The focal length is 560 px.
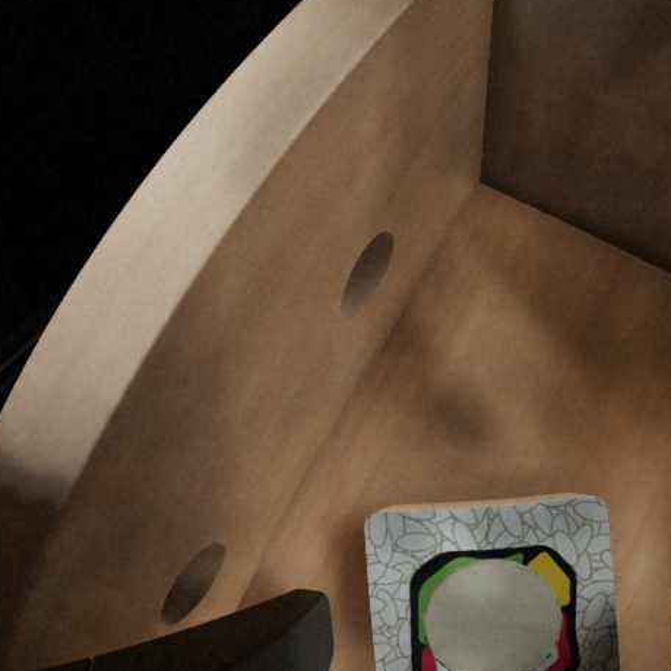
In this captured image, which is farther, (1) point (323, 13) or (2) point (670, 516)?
(2) point (670, 516)

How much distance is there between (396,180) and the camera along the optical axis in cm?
7.0

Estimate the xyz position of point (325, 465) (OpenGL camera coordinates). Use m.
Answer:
(-0.003, -0.025, -0.105)

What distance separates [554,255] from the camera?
105mm

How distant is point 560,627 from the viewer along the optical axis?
0.229 ft

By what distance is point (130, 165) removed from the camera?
117 millimetres

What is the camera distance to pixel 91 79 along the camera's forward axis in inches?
3.48

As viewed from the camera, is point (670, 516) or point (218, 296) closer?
point (218, 296)

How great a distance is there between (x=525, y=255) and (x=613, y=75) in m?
0.048

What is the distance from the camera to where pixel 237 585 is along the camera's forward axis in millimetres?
95

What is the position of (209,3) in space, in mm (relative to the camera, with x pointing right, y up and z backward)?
(-26, 58, -87)

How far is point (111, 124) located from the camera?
0.100 meters

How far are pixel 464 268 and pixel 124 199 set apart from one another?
0.267 ft

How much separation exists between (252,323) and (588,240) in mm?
79

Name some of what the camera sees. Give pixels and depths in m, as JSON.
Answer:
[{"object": "white patterned block", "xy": [535, 627], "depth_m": 0.071}]

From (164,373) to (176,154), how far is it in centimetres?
1.9

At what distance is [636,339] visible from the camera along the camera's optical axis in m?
0.097

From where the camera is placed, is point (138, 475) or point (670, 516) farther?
point (670, 516)
